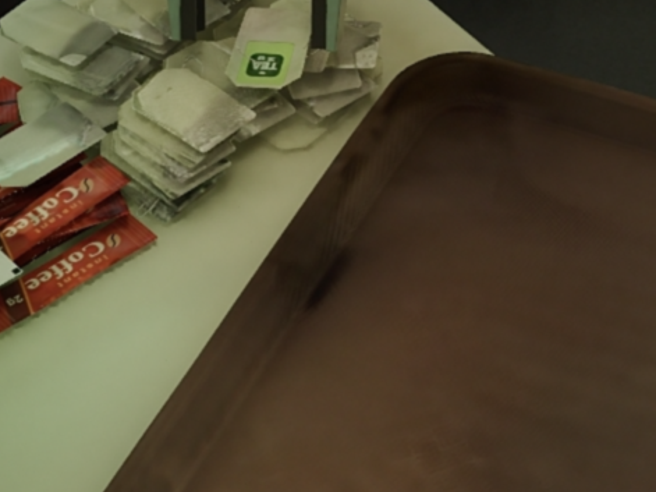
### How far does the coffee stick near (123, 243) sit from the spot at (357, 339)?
roughly 13.4 cm

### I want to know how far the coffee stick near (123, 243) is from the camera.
It's about 97.9 cm away.

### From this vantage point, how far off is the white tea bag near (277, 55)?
That's 101.6 cm.

